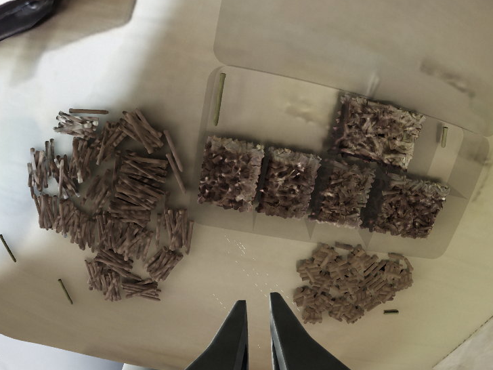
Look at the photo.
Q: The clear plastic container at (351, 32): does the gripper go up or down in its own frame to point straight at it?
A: Up
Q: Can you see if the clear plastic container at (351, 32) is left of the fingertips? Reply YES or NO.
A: NO
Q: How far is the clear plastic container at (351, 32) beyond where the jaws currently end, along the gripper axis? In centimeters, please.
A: About 3 centimeters
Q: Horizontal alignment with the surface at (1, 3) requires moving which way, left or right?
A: Left
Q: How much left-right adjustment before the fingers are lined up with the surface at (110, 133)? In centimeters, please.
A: 6 centimeters to the left
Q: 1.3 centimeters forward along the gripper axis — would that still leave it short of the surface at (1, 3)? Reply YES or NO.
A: YES
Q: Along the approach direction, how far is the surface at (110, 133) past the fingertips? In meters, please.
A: About 0.05 meters
